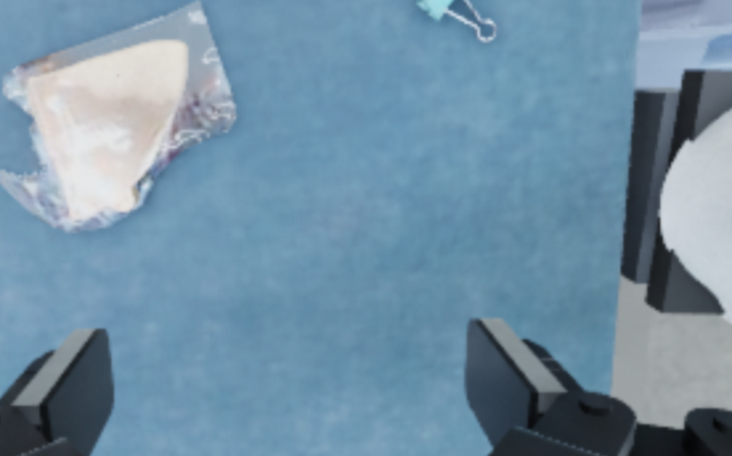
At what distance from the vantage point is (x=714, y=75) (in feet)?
1.418

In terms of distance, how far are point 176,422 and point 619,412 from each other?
0.431 m

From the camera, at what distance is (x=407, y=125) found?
0.435 meters

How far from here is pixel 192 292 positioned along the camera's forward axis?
444mm

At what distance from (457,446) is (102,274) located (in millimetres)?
311

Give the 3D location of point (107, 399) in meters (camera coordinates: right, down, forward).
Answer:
(-0.062, 0.040, 0.136)

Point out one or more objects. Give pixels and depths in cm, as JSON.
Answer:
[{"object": "tan package", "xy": [133, 75], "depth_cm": 38.1}]

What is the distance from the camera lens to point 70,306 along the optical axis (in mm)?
434

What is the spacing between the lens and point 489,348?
0.440 ft

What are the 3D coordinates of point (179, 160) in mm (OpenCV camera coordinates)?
(-137, -49, 419)

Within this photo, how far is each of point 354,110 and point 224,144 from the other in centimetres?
9.4

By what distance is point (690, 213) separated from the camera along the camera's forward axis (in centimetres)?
43.4

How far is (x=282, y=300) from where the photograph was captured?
0.455 metres

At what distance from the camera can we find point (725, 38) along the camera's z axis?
0.866m

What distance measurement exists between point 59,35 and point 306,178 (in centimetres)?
19.5
